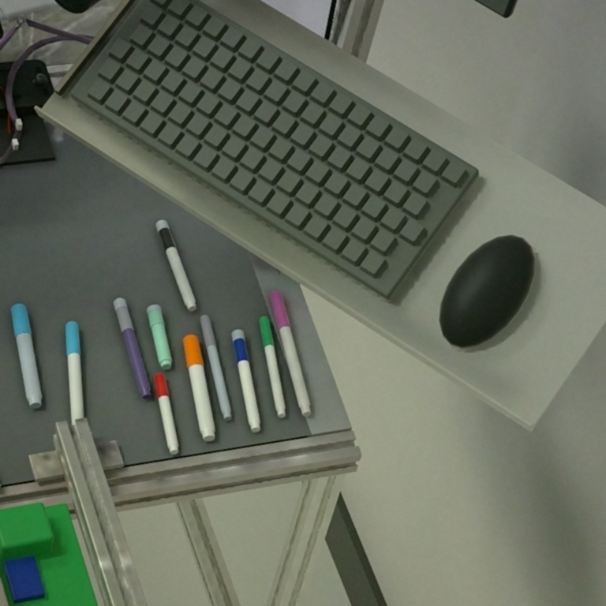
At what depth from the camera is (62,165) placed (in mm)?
2034

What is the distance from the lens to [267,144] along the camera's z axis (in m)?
1.617

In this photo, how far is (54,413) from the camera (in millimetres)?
1829

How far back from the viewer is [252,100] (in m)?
1.630

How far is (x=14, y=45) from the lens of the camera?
2.145 metres

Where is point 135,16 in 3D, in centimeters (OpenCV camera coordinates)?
(-14.5, -24.8, 167.4)

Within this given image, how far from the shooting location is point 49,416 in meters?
1.825

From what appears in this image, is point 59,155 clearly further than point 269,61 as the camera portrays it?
Yes

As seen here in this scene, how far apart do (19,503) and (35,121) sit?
0.483 meters

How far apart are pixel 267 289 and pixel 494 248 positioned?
1.498 ft

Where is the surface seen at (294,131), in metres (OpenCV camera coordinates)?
(-0.007, -0.144, 1.617)

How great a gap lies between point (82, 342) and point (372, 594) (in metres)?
0.821

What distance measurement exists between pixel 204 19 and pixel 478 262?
327 millimetres

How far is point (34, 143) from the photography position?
2.040 metres

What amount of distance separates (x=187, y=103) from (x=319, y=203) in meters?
0.149

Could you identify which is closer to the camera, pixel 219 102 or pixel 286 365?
pixel 219 102

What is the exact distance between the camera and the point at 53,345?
188.0cm

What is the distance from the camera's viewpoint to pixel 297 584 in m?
2.107

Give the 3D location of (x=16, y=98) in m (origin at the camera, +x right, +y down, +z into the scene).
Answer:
(-0.306, -0.218, 2.060)

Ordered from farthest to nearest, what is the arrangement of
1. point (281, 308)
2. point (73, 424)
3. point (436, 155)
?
point (281, 308) → point (73, 424) → point (436, 155)

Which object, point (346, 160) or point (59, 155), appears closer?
point (346, 160)

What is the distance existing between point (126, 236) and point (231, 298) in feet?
0.425

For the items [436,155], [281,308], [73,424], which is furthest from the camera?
[281,308]
